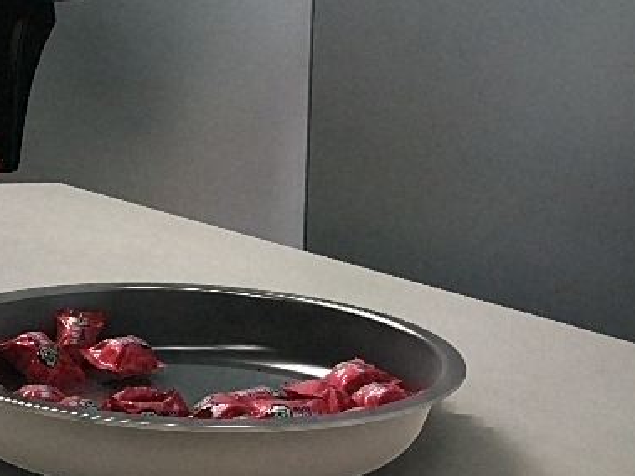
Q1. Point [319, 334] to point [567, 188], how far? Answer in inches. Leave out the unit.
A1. 22.5

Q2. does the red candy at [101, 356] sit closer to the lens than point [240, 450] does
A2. no

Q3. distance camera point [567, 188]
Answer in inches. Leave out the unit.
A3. 44.5

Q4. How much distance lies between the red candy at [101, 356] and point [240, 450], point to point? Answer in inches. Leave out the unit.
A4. 6.6

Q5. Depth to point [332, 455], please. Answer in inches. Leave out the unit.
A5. 17.6

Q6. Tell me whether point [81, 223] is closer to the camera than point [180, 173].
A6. yes

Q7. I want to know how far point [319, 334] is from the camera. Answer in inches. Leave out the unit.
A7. 24.2

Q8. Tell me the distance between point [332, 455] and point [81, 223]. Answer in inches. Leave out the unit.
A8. 24.5

